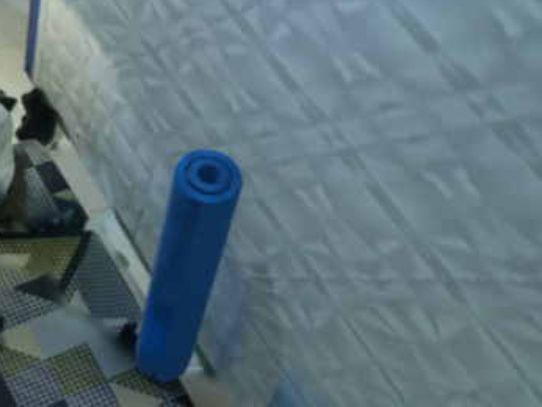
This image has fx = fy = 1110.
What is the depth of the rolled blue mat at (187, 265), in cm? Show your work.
Physical size: about 16.2 cm
Edges: (155, 256), (216, 274)
Size in pixels = sqrt((216 - 155)^2 + (274 - 256)^2) = 64 px
Depth = focal length * physical size / size in pixels = 1110 * 16.2 / 64 = 281.0 cm
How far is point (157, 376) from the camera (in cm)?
318.3
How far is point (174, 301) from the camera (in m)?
2.881
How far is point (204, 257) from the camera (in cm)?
272.7
